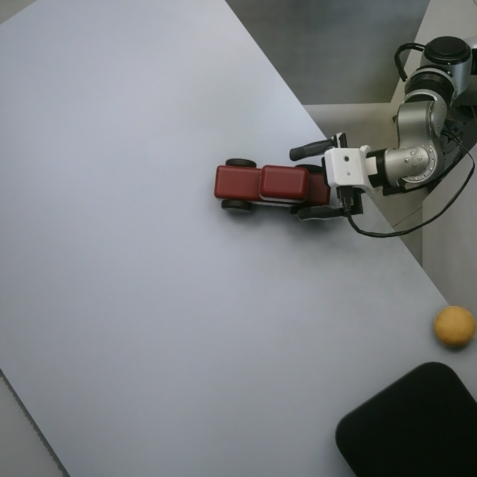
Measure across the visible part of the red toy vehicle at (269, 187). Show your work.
Actual span ≈ 16.3 cm
Opposite edges: (215, 183), (330, 192)
Apparent span = sqrt((330 - 215)^2 + (192 - 183)^2) = 115 px
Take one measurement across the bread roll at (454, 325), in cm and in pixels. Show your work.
Actual span ≈ 5.7 cm
Opposite edges: (454, 306), (454, 347)
Apparent span = 347 - 306 = 41 px
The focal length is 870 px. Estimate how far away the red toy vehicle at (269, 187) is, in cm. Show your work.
Distance = focal length * actual span / apparent span = 870 * 16.3 / 115 = 123.3 cm
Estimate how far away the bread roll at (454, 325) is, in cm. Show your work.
Distance = focal length * actual span / apparent span = 870 * 5.7 / 41 = 121.0 cm
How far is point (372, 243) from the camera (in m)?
1.262
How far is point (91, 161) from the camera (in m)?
1.302
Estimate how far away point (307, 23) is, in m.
1.697
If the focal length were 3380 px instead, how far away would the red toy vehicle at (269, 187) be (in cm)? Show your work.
Distance = focal length * actual span / apparent span = 3380 * 16.3 / 115 = 479.1 cm
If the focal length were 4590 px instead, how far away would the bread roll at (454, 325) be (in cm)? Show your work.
Distance = focal length * actual span / apparent span = 4590 * 5.7 / 41 = 638.1 cm
